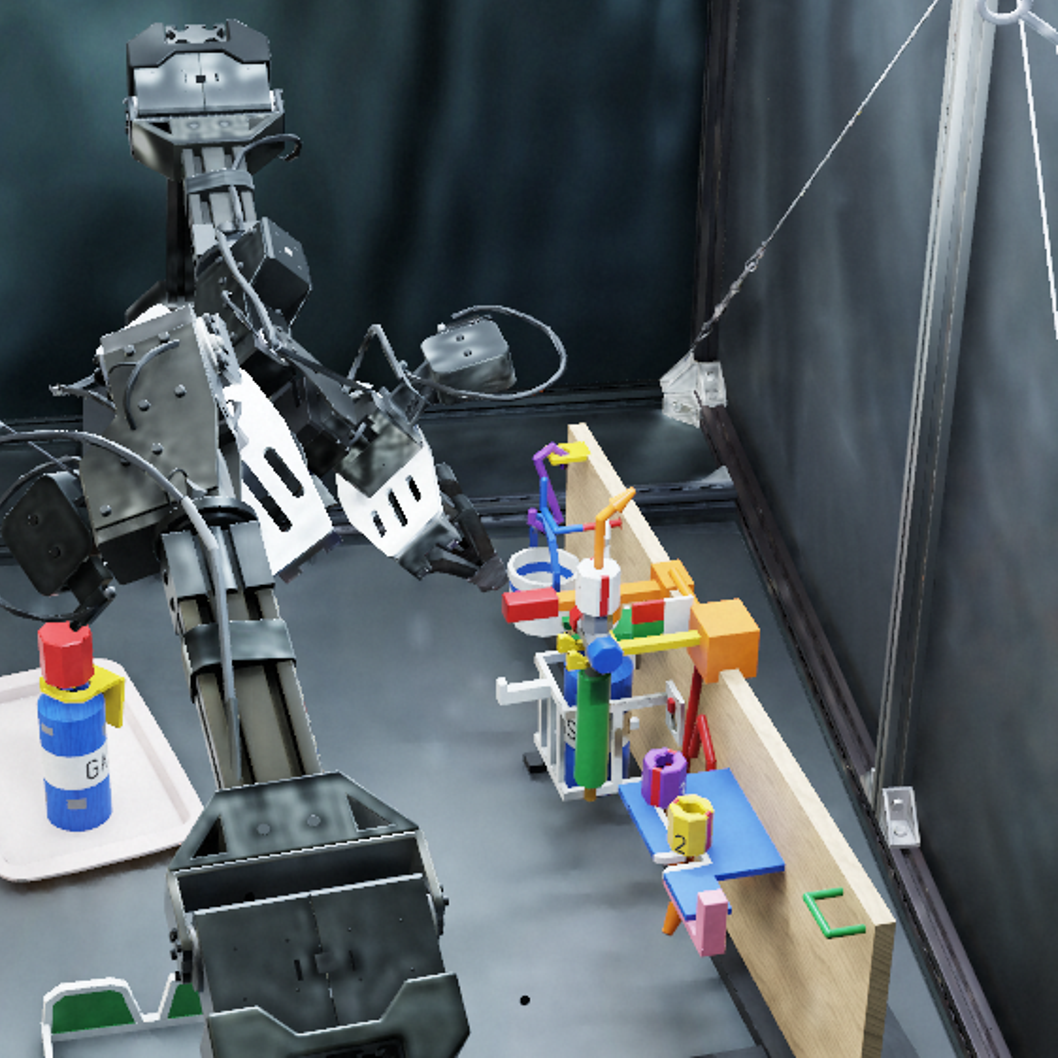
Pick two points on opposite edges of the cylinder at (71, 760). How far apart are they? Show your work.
True size ≈ 4.4 cm
Edge pixels: (41, 763), (108, 758)
Size in pixels = sqrt((108 - 41)^2 + (763 - 758)^2) = 67 px
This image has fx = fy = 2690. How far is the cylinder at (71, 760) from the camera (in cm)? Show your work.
Depth = focal length * true size / size in pixels = 2690 * 4.4 / 67 = 176.7 cm
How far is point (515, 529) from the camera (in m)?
2.112
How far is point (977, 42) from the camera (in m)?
1.483
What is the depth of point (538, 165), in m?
2.160
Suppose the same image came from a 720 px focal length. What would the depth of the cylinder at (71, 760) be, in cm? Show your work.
Depth = focal length * true size / size in pixels = 720 * 4.4 / 67 = 47.3 cm
